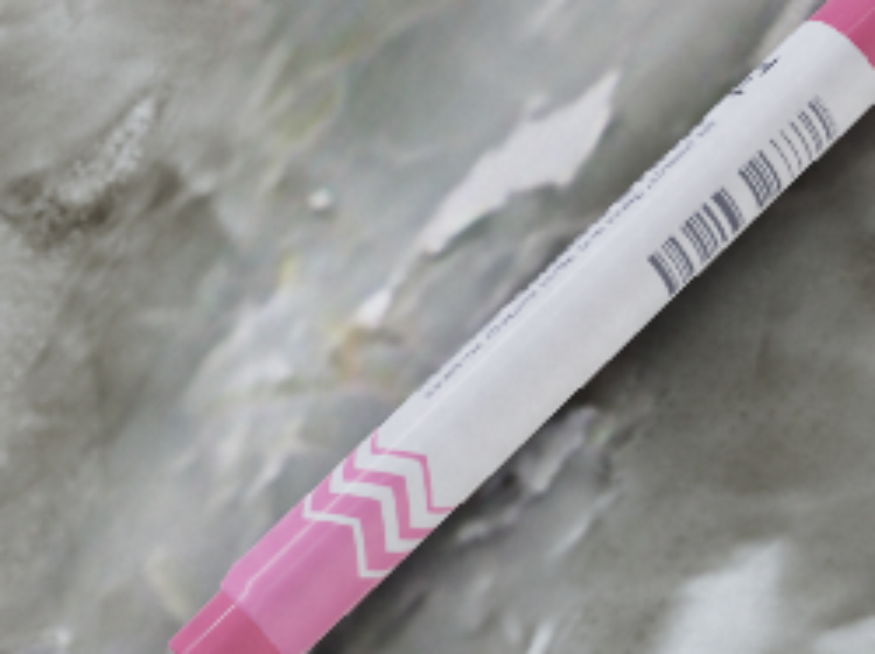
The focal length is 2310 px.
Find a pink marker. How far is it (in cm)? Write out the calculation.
Pixel: (362, 508)
Opposite edges: (490, 325), (564, 402)
Span in pixels = sqrt((564 - 490)^2 + (402 - 325)^2) = 107 px
Real span: about 1.0 cm
Distance = focal length * real span / span in pixels = 2310 * 1.0 / 107 = 21.6 cm
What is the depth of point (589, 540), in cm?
22.7
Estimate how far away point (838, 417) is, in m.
0.231
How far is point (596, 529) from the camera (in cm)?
22.7
